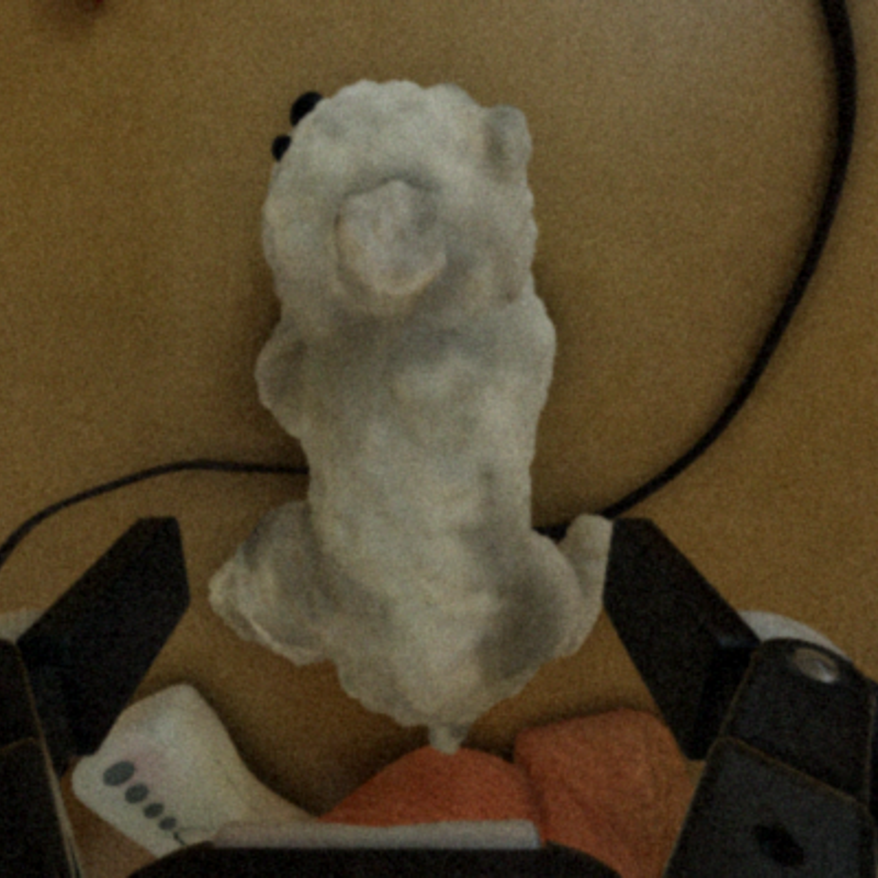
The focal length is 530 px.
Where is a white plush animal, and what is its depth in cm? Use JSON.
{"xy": [415, 246], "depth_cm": 8.9}
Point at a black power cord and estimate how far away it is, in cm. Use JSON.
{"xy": [833, 16], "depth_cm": 15.1}
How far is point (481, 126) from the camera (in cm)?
10.0
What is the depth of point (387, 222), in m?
0.087
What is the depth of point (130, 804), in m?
0.219
